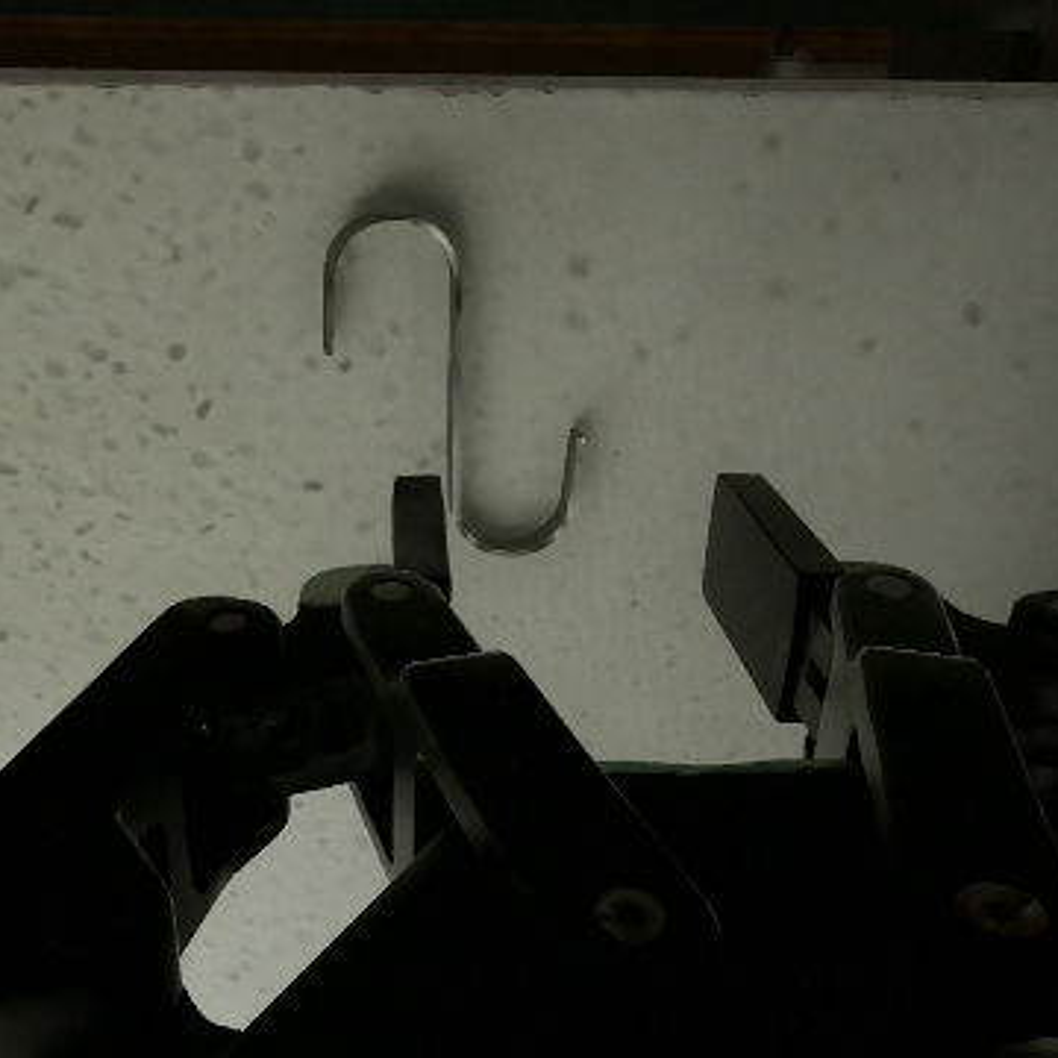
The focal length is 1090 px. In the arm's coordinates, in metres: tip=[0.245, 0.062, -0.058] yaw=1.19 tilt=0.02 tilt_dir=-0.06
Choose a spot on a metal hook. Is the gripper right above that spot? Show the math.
Metal hook: at (360, 224)
Where the gripper would land: (536, 435)
Error right in the picture ≈ -0.033 m
Error up in the picture ≈ 0.040 m
Picture right, in the arm's axes = (cos(yaw), sin(yaw)) = (cos(1.19), sin(1.19)) = (0.372, 0.928)
Picture up, in the arm's axes = (-sin(yaw), cos(yaw)) = (-0.928, 0.372)
Move = error right × picture right + error up × picture up = -0.033 × (0.372, 0.928) + 0.040 × (-0.928, 0.372) = (-0.049, -0.016) m
New position = tip + move = (0.245, 0.062) + (-0.049, -0.016) = (0.196, 0.046) m
Length of the move = √((-0.049)² + (-0.016)²) = 0.052 m
Lined up (within 0.02 m)? 0.052 ≥ 0.02, so no
